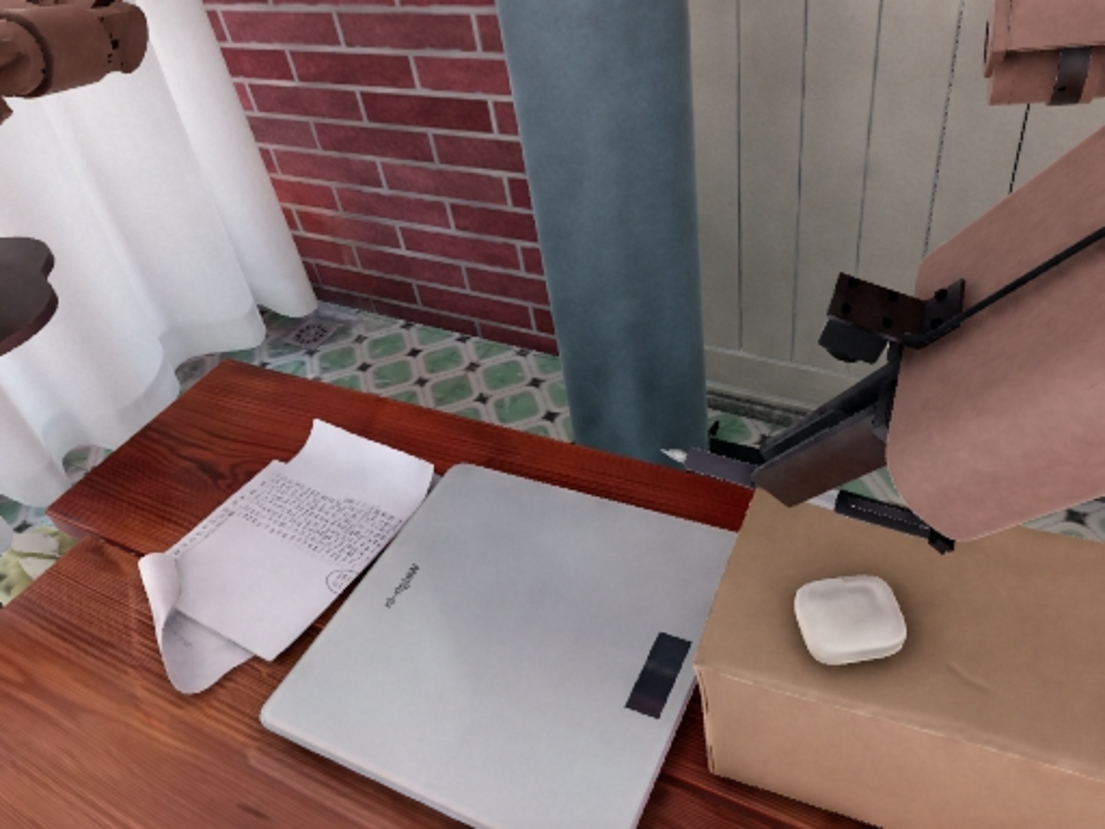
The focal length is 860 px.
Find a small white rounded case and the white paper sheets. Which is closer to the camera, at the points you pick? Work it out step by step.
Small white rounded case: at (831, 629), depth: about 42.5 cm
White paper sheets: at (257, 605), depth: about 66.9 cm
Comparison: 42.5 < 66.9
Closer: small white rounded case
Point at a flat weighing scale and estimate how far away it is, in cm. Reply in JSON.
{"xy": [497, 698], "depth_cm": 55.6}
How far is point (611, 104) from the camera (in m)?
0.769
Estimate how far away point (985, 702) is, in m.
0.407
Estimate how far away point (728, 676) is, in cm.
43.9
